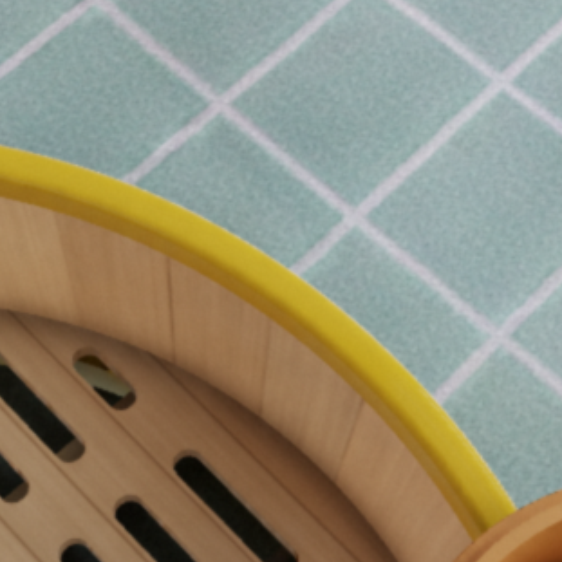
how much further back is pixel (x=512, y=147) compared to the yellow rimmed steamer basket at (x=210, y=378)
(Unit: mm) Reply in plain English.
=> Measured from the camera, pixel (x=512, y=147) sits behind the yellow rimmed steamer basket at (x=210, y=378) by 51 millimeters.
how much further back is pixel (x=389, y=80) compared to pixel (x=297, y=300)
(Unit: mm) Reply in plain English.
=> Measured from the camera, pixel (x=389, y=80) sits behind pixel (x=297, y=300) by 101 millimeters.
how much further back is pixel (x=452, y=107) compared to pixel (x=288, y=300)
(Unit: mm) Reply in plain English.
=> Measured from the camera, pixel (x=452, y=107) sits behind pixel (x=288, y=300) by 99 millimeters.
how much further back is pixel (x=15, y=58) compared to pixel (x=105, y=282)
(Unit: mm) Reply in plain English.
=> Measured from the camera, pixel (x=15, y=58) sits behind pixel (x=105, y=282) by 69 millimeters.
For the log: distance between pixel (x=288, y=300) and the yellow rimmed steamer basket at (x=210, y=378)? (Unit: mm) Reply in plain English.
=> Pixel (x=288, y=300) and the yellow rimmed steamer basket at (x=210, y=378) are 48 millimeters apart.
